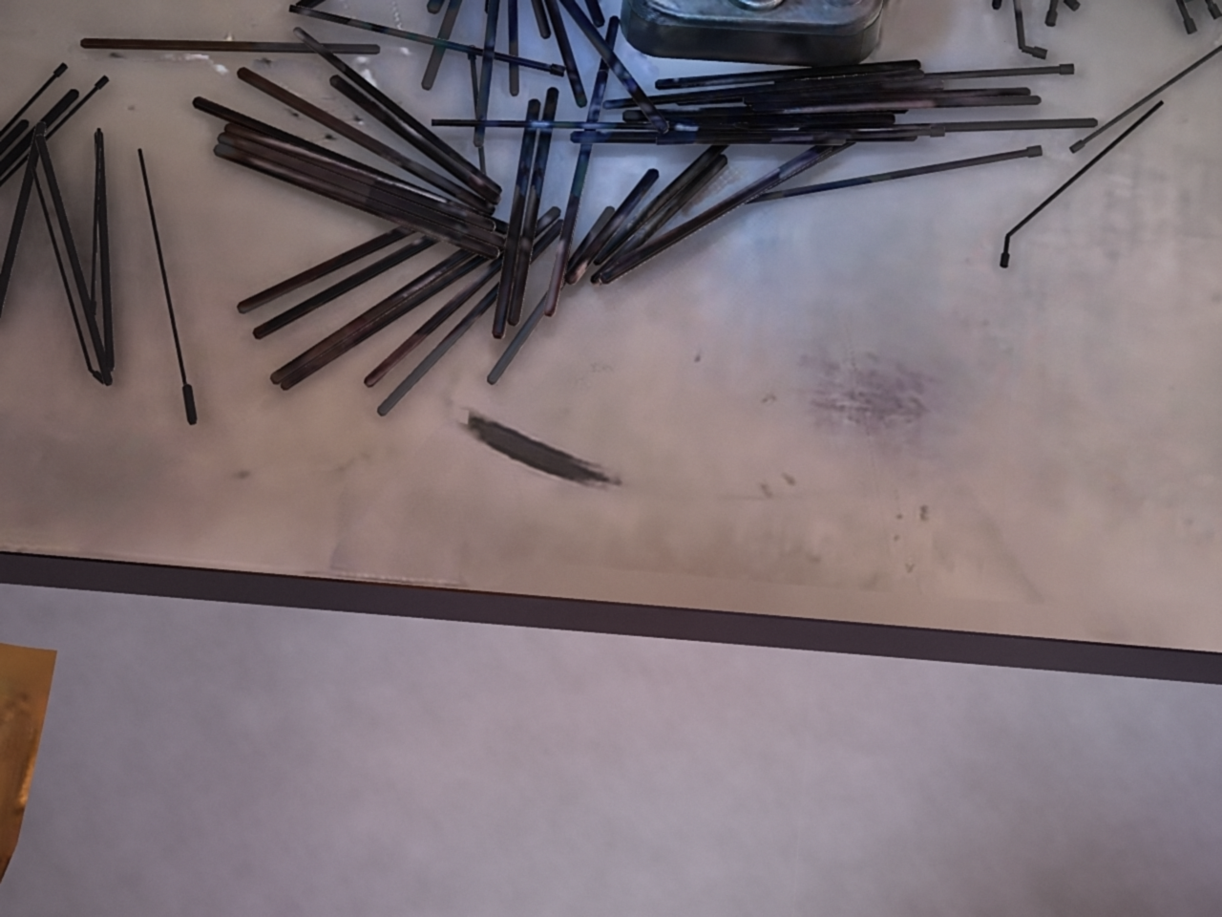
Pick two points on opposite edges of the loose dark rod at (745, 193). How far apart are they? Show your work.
Actual size ≈ 9.6 cm
Edges: (600, 281), (827, 145)
Size in the image = √((827 - 600)² + (281 - 145)²) = 265 px
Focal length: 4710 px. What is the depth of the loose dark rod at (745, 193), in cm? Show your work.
Depth = focal length × actual size / size in the image = 4710 × 9.6 / 265 = 170.6 cm
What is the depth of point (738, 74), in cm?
164.0
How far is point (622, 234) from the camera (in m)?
1.614
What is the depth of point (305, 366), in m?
1.594
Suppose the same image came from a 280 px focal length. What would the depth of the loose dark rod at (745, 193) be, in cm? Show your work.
Depth = focal length × actual size / size in the image = 280 × 9.6 / 265 = 10.1 cm
